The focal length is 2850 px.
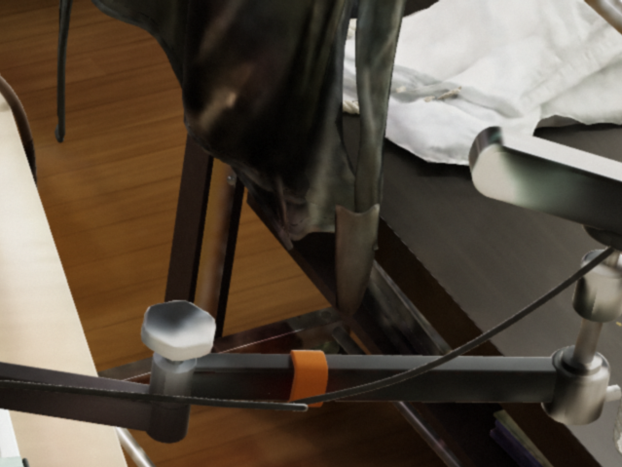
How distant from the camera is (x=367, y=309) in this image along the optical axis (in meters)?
2.929

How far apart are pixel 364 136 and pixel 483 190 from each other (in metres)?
1.129

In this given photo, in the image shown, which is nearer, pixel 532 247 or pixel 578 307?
pixel 578 307

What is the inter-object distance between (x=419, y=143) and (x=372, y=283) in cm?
21.8

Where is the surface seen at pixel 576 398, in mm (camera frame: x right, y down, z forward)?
(142, 88, 1521)

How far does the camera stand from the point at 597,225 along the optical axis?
57.68 inches

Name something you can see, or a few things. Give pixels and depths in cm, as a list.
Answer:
- dark jacket (239, 85): 260.4 cm

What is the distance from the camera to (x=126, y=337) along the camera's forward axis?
3.204 m

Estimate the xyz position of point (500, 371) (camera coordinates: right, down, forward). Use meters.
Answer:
(0.101, 0.073, 1.513)

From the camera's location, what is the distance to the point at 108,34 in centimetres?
370.5

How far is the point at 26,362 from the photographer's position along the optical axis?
6.432ft

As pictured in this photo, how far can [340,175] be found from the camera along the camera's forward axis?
8.790 feet

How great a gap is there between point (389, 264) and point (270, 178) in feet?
0.458

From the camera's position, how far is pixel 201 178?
2.997 meters

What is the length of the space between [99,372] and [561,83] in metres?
0.567

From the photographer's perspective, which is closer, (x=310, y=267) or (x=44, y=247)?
(x=44, y=247)

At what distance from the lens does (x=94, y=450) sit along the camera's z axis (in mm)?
1893

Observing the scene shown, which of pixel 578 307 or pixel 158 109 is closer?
pixel 578 307
